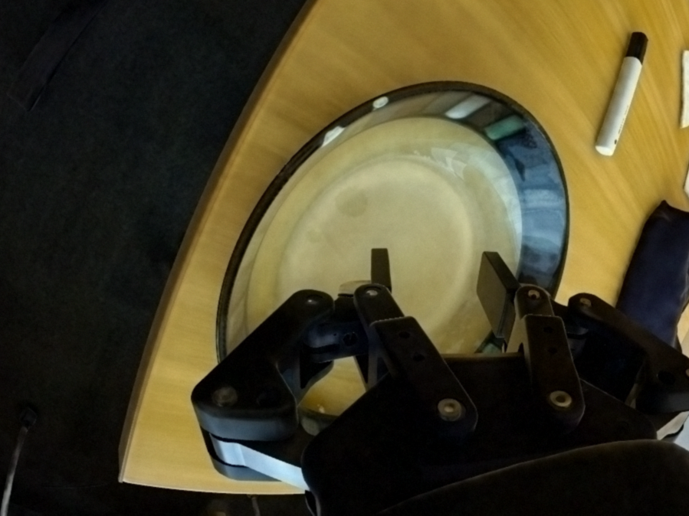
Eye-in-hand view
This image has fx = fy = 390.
- fingertips → the white marker at column 628, row 80: 29cm
- lens-to-point at column 254, row 158 distance: 17cm
- the dark blue jacket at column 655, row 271 position wrt fingertips: 34cm to the right / 12cm down / 21cm forward
- left-right and up-down from the gripper's centerline to the point at column 254, row 158: 8cm to the left / 5cm up
